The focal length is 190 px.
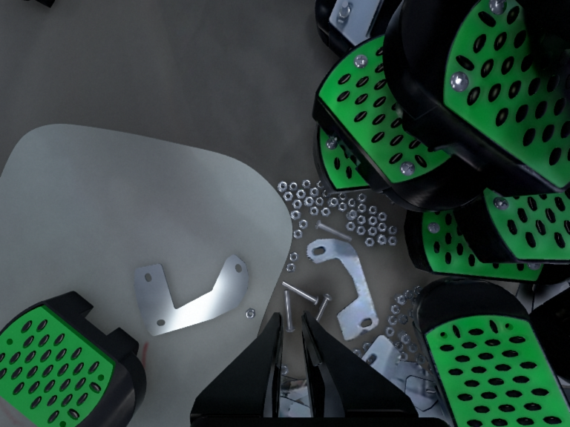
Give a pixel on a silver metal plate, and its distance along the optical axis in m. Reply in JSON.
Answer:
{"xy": [418, 398], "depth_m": 0.146}

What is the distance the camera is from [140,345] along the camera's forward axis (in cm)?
14.7

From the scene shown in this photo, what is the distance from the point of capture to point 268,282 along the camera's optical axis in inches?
5.85

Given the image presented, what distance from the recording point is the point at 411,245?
0.144 metres

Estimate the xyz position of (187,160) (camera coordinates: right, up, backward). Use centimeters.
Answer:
(-8.0, 4.3, -15.2)

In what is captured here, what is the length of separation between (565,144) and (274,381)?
0.569ft

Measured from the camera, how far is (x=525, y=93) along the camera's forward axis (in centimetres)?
7.7

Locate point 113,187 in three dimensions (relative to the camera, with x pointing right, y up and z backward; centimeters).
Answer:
(-13.8, 2.1, -15.1)

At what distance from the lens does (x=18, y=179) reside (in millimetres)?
150

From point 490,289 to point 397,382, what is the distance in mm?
100

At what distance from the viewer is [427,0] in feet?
0.233

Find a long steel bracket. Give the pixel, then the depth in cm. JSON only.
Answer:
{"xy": [367, 311], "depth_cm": 15.0}

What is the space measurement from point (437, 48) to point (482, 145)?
42mm

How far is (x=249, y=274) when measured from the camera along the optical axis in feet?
0.491

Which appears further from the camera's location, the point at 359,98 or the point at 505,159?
the point at 359,98

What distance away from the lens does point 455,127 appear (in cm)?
7.5

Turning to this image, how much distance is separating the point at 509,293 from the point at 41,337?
1.037 feet

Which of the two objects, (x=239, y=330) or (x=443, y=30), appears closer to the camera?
(x=443, y=30)

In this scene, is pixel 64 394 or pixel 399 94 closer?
pixel 399 94
